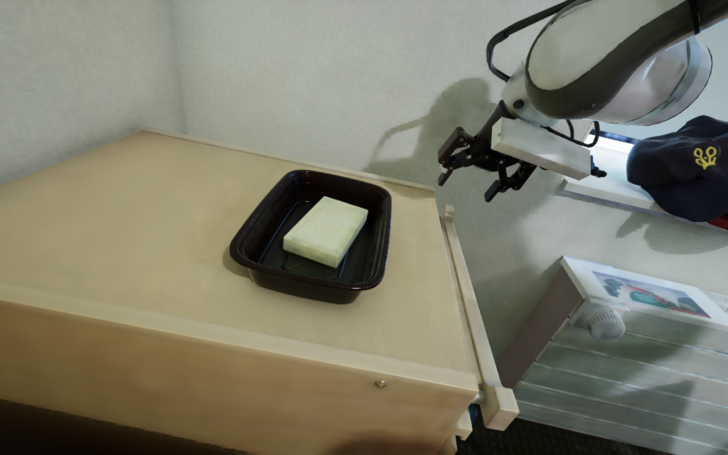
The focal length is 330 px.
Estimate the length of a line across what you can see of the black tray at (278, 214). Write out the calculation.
Actual size ≈ 15.0 cm
Edges: (245, 221), (388, 250)
Size in the image = √((388 − 245)² + (250 − 221)²) = 146 px
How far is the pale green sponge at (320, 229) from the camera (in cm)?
39.2
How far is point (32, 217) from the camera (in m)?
0.346
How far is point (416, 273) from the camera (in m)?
0.388
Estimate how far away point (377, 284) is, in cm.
29.5
